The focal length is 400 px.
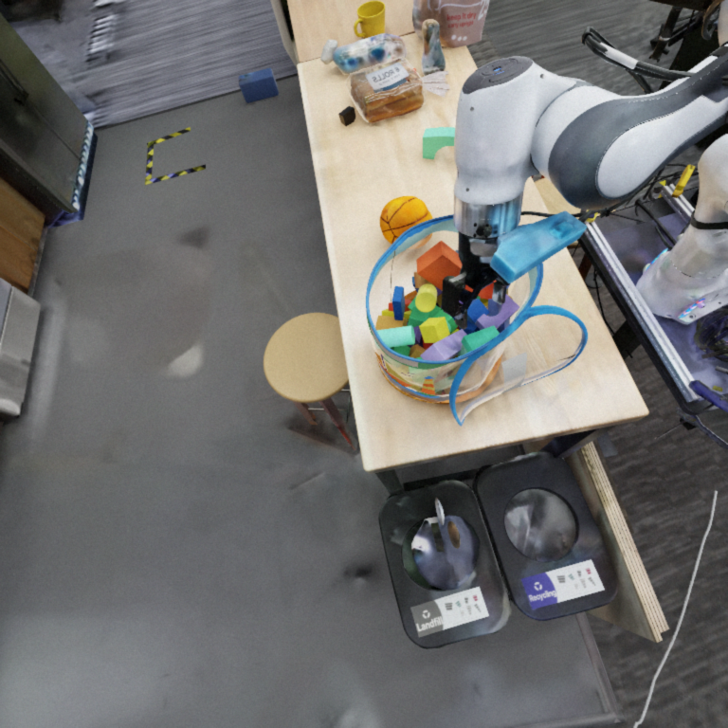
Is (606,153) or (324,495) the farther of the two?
(324,495)

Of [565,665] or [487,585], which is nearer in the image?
[487,585]

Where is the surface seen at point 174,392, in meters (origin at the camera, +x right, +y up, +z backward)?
(-1.005, -0.154, -2.138)

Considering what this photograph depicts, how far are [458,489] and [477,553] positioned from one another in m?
0.180

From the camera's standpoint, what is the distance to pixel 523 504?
122.9cm

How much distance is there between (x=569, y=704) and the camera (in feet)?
4.543

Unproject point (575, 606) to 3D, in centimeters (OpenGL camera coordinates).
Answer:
(56.8, -64.9, -107.8)

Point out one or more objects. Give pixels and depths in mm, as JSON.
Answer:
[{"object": "large green arch", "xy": [429, 147], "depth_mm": 1164}, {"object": "stool", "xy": [316, 354], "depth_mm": 1347}, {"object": "bin", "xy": [426, 549], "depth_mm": 1173}]

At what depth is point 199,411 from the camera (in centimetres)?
206.9

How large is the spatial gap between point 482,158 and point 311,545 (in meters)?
1.660

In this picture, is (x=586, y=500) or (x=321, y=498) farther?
(x=321, y=498)

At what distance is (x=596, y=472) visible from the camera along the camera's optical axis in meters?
1.122

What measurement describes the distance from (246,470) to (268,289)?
1025 millimetres

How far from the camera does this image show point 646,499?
1.601 m

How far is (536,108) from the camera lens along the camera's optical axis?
0.440 metres

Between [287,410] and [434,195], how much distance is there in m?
1.253

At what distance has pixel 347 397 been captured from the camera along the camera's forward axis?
1975mm

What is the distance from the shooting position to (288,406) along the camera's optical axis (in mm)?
2005
